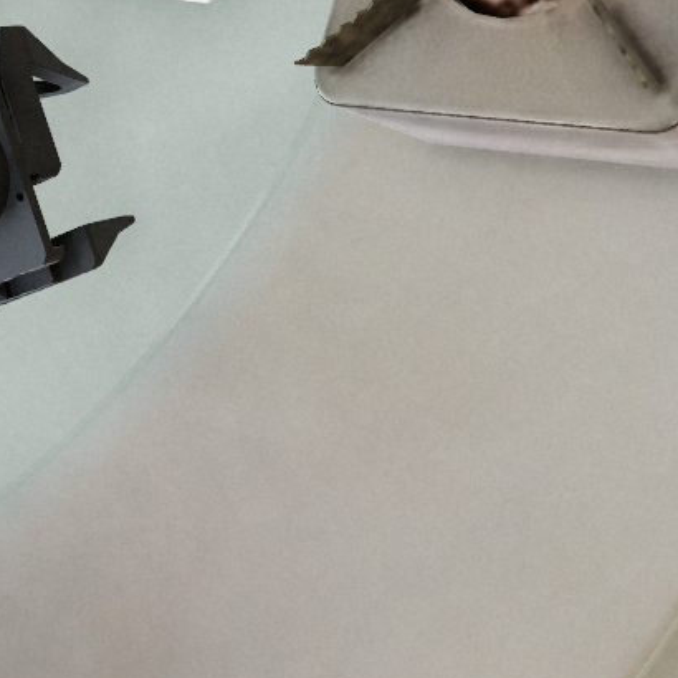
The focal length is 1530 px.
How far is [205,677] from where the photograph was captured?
689 millimetres

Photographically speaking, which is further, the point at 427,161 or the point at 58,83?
the point at 58,83

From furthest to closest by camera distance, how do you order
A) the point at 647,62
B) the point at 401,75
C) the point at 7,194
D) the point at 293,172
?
the point at 293,172, the point at 7,194, the point at 401,75, the point at 647,62

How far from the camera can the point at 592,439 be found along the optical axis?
608 millimetres

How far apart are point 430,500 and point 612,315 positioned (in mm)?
108

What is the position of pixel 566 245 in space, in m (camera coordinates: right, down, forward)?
(0.093, -0.038, 0.633)

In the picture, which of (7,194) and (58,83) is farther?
(58,83)

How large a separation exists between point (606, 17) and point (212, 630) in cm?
32.4

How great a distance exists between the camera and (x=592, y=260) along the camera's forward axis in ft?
2.048

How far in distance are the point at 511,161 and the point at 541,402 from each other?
0.350 ft

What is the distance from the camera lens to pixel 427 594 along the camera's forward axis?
634 mm

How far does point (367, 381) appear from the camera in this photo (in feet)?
2.213

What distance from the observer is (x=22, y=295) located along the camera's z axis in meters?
0.702

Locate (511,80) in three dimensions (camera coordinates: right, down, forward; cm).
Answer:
(6.5, -9.7, 57.6)

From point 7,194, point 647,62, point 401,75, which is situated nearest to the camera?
point 647,62

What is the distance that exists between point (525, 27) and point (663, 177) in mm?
88

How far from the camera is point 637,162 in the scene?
2.006ft

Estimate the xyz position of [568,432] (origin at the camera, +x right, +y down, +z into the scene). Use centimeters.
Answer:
(9.0, 3.6, 61.4)

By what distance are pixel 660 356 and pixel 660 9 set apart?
0.443 ft

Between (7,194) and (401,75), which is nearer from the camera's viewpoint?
(401,75)

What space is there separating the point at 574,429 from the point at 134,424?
0.235 m

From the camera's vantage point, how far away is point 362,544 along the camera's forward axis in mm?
657

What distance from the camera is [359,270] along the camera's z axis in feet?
2.265
